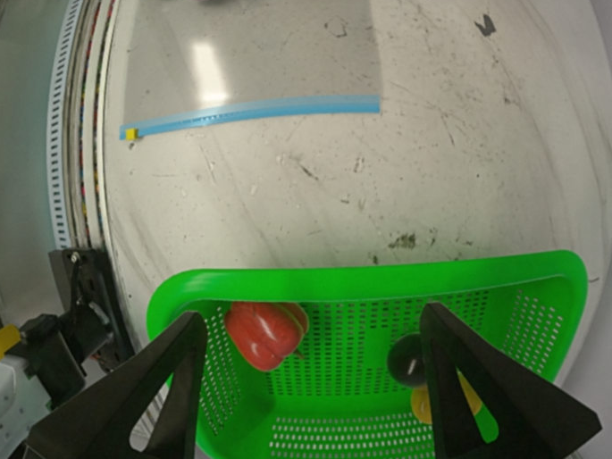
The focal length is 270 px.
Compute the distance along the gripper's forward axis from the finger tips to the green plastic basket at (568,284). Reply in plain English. 1.3 in more.
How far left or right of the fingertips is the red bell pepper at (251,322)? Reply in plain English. Just about 1.8 in to the left.
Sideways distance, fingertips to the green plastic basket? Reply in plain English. Maybe 8.6 in to the right.
